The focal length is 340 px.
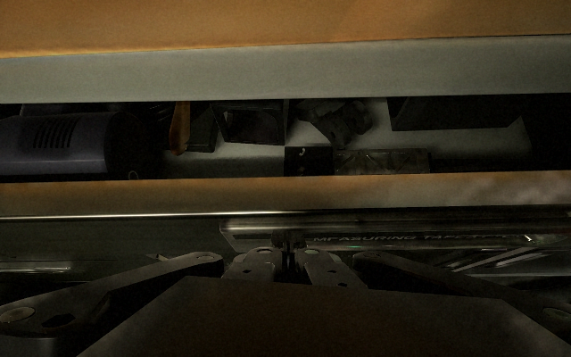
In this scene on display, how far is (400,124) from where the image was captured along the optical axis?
0.235 metres

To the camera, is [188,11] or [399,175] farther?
[399,175]

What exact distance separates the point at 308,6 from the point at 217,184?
0.266 feet

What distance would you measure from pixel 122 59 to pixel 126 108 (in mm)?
91

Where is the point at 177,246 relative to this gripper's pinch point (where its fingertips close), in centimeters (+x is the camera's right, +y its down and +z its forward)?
(-6.6, 0.7, 4.7)

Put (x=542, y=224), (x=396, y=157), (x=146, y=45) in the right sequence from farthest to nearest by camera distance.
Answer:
(x=396, y=157)
(x=542, y=224)
(x=146, y=45)

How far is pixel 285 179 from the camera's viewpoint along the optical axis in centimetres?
15.2

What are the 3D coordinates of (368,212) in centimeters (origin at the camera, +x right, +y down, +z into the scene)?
(3.6, 1.5, 14.6)

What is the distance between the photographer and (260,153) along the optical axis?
241 millimetres

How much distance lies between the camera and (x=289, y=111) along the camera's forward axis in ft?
0.835

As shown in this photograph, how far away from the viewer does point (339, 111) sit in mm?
242

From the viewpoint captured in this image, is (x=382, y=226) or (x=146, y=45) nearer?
(x=146, y=45)

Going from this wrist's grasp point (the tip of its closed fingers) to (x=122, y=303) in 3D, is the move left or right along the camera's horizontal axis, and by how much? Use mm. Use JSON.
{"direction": "left", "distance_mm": 41}

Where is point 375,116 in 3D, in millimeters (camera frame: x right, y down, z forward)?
(67, -46, 251)

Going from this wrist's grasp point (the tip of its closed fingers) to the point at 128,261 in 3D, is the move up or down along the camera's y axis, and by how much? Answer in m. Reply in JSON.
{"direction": "down", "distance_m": 0.107}

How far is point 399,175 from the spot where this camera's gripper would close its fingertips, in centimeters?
6.2

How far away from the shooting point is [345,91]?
15.8 cm

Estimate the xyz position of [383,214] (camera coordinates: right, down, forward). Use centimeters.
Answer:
(4.2, 1.6, 14.6)

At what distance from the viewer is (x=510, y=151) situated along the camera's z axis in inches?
9.30

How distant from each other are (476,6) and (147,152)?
0.196 m

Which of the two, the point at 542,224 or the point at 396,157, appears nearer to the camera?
the point at 542,224

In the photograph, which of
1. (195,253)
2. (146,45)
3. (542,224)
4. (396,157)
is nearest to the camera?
(195,253)

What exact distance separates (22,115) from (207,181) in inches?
5.15

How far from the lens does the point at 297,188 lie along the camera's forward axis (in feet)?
0.492

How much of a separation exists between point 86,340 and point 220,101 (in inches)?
6.29

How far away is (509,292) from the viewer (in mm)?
80
